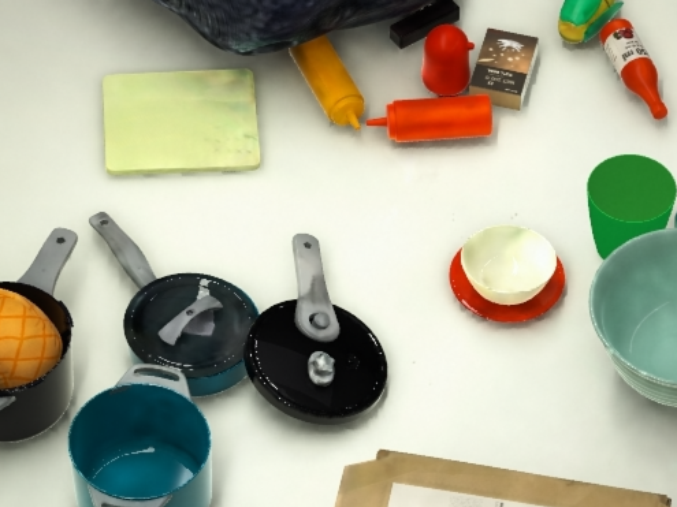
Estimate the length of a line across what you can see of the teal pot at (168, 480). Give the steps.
Physical size ≈ 11.3 cm
Opposite edges: (70, 459), (210, 453)
Apparent size = √((210 − 70)² + (459 − 453)²) = 140 px
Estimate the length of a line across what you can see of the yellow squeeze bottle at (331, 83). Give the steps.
Physical size ≈ 3.6 cm
Opposite edges: (314, 94), (349, 73)
Apparent size = √((349 − 314)² + (94 − 73)²) = 41 px
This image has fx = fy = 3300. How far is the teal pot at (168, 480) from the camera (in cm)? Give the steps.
Depth = focal length × physical size ÷ apparent size = 3300 × 11.3 ÷ 140 = 266.4 cm
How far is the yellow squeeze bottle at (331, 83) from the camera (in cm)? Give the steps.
Depth = focal length × physical size ÷ apparent size = 3300 × 3.6 ÷ 41 = 289.8 cm
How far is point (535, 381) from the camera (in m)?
2.787
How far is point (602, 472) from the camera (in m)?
2.732
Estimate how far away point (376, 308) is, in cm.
282.8
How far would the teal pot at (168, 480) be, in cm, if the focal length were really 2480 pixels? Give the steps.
Depth = focal length × physical size ÷ apparent size = 2480 × 11.3 ÷ 140 = 200.2 cm
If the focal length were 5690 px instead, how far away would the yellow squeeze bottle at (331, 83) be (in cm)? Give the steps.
Depth = focal length × physical size ÷ apparent size = 5690 × 3.6 ÷ 41 = 499.6 cm
